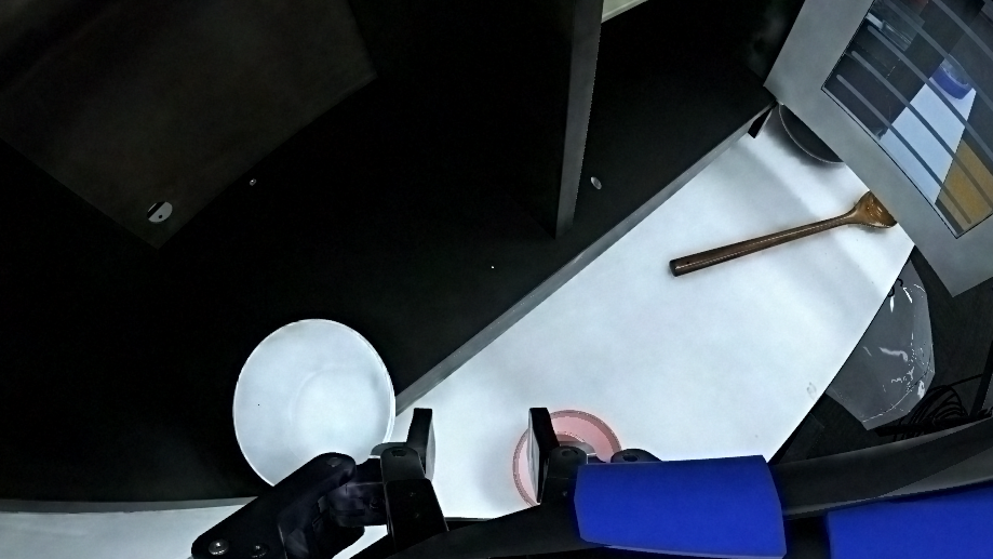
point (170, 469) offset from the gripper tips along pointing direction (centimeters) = 3
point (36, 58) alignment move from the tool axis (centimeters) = left 30; up 22
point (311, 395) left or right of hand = left
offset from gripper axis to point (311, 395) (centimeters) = left 12; down 4
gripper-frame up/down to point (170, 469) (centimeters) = down 5
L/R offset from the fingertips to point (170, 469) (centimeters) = left 18
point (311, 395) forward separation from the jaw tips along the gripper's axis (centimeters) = 15
